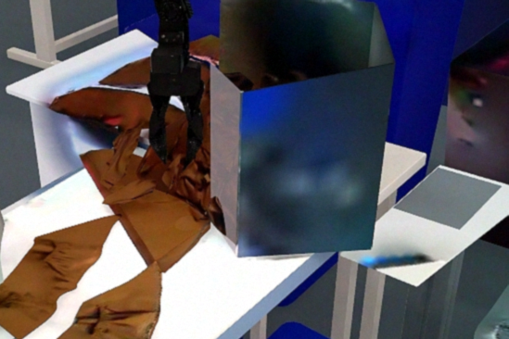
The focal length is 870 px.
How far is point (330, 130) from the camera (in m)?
1.273
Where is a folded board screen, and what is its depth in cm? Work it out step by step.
Location: (298, 187)
Endpoints: (210, 128), (387, 128)
Size in the image = 387 - 210 = 177 px
True size ≈ 26.6 cm
Depth = focal length · true size / size in the image = 870 · 26.6 / 177 = 130.7 cm
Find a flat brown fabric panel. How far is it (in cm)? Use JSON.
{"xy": [161, 209], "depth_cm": 149.4}
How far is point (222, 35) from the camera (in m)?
1.627
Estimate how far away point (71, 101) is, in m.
1.739
